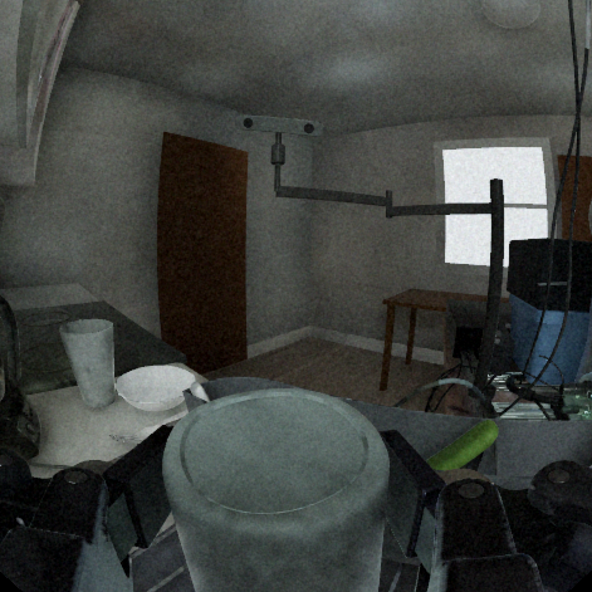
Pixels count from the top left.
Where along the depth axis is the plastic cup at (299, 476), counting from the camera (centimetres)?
Roughly 5.5 centimetres.
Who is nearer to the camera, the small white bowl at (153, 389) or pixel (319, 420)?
Going with pixel (319, 420).
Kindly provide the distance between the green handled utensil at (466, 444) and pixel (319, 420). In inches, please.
It's about 4.4 inches.
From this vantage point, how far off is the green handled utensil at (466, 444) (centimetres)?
Around 12.7 centimetres.
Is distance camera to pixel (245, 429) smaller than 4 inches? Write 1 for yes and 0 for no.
1
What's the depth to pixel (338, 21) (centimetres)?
108.8 centimetres.
